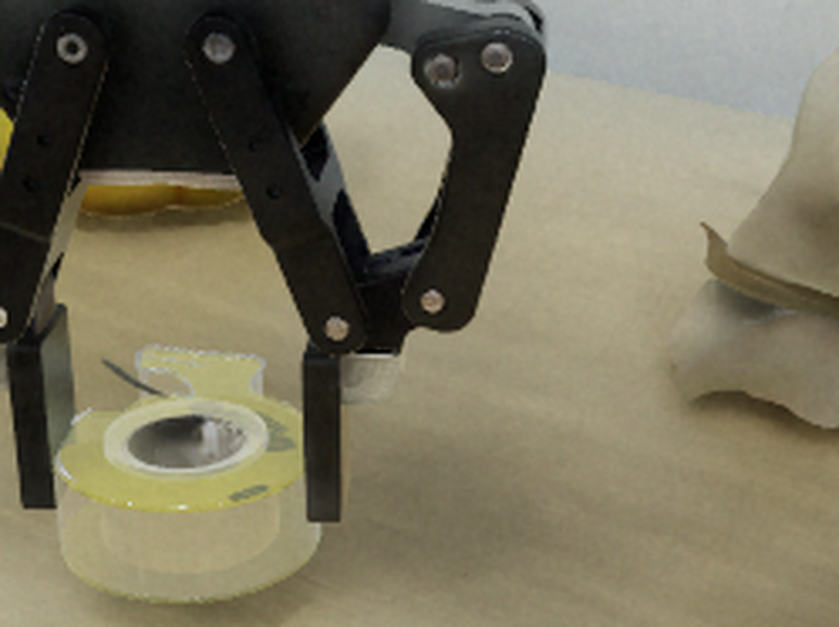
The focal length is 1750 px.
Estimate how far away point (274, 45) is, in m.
0.306
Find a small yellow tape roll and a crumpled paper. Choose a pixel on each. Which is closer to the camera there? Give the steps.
Small yellow tape roll: pixel (193, 537), depth ~ 33.7 cm
Crumpled paper: pixel (803, 267), depth ~ 46.0 cm
Depths: 33.7 < 46.0
Answer: small yellow tape roll
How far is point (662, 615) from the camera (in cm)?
37.0
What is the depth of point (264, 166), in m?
0.309
